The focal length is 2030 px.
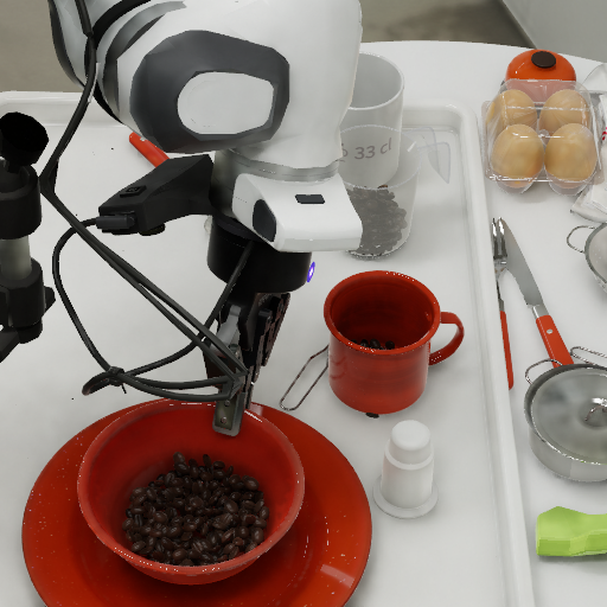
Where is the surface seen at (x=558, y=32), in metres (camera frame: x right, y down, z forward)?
(0.383, -0.406, 3.042)

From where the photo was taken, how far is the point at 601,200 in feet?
5.840

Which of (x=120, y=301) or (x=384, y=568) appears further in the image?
(x=120, y=301)

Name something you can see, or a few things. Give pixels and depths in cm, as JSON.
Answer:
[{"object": "knife", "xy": [524, 275], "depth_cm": 172.8}, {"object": "steel pot", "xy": [568, 465], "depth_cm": 155.7}, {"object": "red mug", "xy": [368, 294], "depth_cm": 161.9}]

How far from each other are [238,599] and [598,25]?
162.6 cm

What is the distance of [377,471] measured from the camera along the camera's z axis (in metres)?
1.568

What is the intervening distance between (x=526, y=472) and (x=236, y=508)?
238mm

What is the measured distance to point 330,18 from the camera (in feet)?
4.471

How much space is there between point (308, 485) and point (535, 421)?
18.2cm

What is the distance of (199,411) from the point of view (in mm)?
1520

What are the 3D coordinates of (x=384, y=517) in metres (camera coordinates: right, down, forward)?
(0.061, 0.162, 1.536)

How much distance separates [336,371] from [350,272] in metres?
0.150

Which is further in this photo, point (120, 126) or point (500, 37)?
point (500, 37)

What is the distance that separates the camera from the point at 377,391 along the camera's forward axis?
1.586m

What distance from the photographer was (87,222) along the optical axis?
4.628 feet

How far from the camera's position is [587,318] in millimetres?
1700

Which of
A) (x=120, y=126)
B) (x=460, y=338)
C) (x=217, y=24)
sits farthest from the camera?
(x=120, y=126)

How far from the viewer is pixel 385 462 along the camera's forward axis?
59.70 inches
